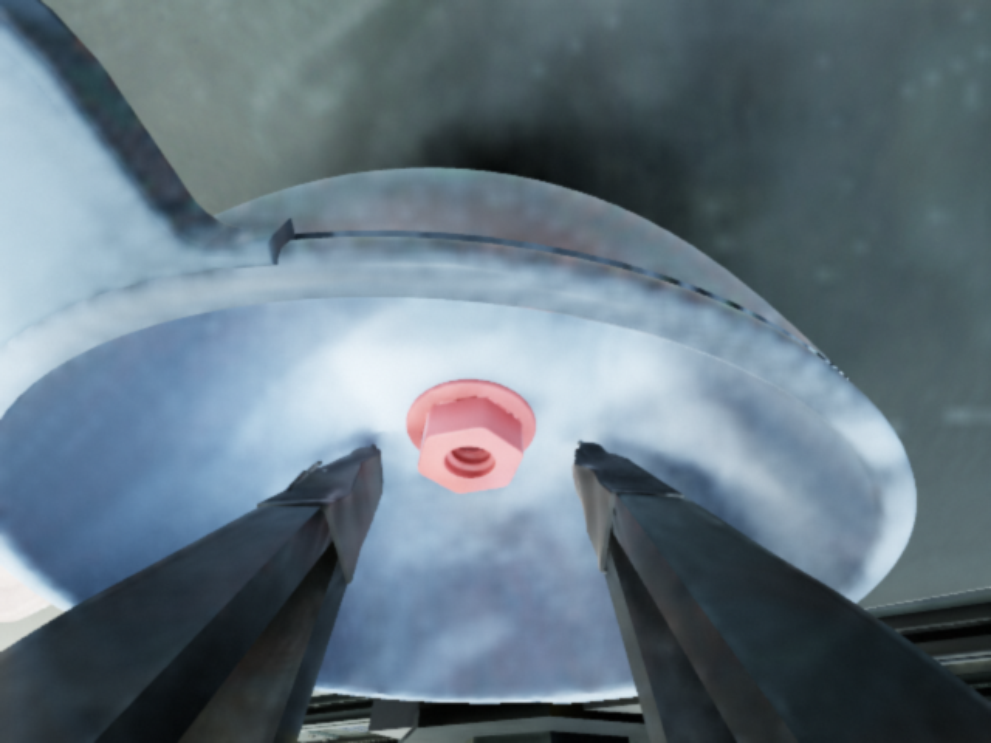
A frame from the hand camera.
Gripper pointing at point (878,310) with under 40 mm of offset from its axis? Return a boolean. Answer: False
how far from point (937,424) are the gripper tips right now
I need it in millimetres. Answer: That's about 133 mm.
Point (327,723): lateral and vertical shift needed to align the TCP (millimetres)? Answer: Adjust 127 mm to the left and 330 mm down.
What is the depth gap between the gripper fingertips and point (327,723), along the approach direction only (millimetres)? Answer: Something like 48 mm.
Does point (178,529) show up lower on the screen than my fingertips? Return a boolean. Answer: True.
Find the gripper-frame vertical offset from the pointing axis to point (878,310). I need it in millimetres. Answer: The gripper's vertical error to point (878,310), expressed in its own frame, is 37 mm up.
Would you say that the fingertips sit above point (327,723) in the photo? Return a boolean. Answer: True.
